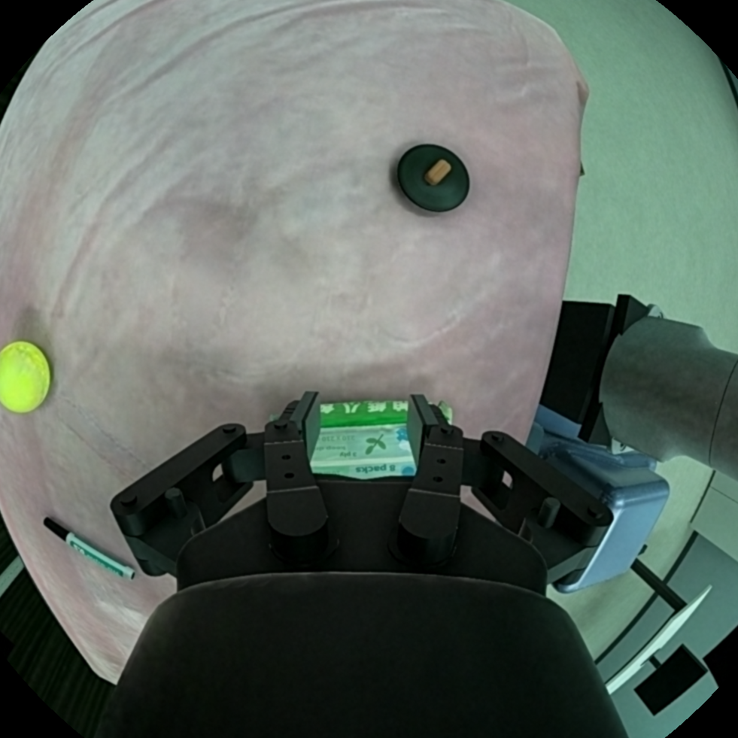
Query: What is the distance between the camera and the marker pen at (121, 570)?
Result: Approximately 0.253 m.
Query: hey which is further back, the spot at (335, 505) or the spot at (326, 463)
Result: The spot at (326, 463).
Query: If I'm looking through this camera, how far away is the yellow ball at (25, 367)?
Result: Approximately 0.167 m.
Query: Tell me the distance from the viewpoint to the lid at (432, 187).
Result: Approximately 0.216 m.
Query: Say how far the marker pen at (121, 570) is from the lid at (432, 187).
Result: Approximately 0.519 m.
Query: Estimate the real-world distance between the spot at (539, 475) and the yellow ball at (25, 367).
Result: Approximately 0.364 m.
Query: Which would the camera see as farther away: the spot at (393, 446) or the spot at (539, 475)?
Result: The spot at (393, 446).
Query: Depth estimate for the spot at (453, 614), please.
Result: Approximately 0.023 m.
